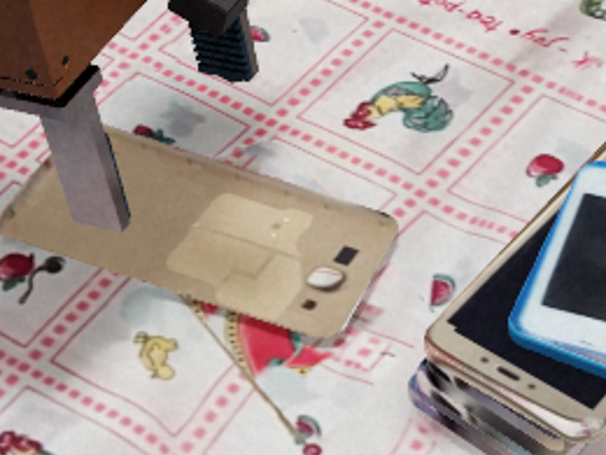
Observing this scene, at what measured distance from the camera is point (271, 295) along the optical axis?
3.651 feet

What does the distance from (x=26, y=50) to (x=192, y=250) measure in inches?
6.97

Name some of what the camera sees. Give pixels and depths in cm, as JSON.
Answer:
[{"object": "gold phone back cover", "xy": [210, 218], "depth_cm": 114.7}, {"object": "stacked phone", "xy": [471, 416], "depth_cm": 104.1}]

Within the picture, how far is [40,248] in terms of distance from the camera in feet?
3.724

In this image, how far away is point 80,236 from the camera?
3.750 ft

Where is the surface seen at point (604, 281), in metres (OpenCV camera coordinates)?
(0.113, 0.020, 1.040)

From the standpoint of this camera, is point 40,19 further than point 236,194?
No

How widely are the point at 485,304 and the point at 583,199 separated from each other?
62mm

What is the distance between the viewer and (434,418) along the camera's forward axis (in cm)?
105.8

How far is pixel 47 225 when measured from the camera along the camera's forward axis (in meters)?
1.149

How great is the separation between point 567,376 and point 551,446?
0.089 ft

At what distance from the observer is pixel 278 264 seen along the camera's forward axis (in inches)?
44.30

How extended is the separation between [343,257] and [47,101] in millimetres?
173

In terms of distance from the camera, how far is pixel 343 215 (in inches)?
45.03

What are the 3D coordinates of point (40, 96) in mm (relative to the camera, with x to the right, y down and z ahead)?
(-95, -47, 1008)

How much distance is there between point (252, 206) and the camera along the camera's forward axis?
115.1 centimetres
